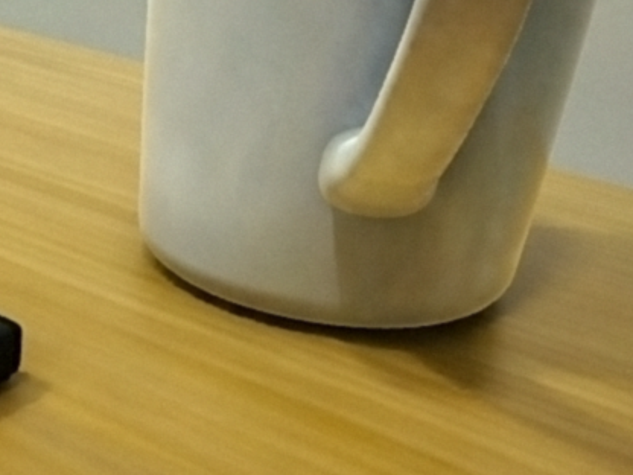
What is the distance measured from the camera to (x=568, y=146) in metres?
0.51

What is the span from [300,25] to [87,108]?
0.18m

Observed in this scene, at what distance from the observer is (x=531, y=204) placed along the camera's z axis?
0.724 feet

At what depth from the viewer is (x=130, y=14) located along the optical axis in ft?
2.02

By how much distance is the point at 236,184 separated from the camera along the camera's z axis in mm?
200

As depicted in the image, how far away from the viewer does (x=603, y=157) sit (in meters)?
0.51

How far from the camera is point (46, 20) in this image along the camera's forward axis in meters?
0.65

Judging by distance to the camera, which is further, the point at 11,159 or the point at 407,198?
the point at 11,159

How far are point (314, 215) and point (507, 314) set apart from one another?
57 millimetres

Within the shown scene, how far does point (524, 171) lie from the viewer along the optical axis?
0.21 metres

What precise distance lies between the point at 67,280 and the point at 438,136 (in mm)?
84

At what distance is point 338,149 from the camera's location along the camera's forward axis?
190 millimetres

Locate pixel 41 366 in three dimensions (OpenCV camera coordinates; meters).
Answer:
(-0.045, 0.021, 0.178)

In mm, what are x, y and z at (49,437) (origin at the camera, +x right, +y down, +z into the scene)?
(-39, 29, 157)

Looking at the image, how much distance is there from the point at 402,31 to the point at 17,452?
0.301 ft

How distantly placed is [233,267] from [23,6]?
0.50 meters

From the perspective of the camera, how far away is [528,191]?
0.21 metres

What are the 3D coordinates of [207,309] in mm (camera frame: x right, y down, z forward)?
(-21, 14, 211)

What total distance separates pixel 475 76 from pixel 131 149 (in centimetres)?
17.1
